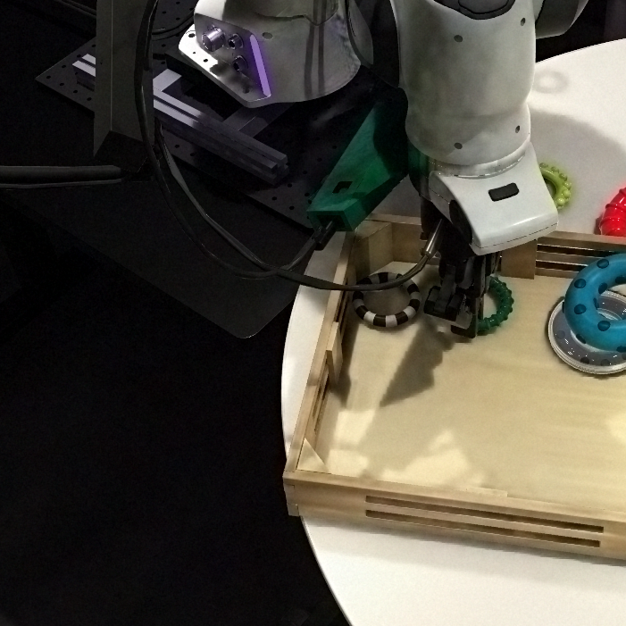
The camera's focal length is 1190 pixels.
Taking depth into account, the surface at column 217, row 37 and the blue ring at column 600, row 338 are 0.61 metres apart.
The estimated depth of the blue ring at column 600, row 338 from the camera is 0.95 metres.
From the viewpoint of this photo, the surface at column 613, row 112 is 1.20 metres away.
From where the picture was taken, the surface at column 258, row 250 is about 1.27 metres away.
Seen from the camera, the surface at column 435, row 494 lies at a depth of 0.86 metres.
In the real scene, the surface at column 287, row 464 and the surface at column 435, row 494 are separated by 0.11 metres, point to point.
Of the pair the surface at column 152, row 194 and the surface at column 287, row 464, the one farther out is the surface at column 152, row 194.
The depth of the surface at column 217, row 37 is 1.33 metres.
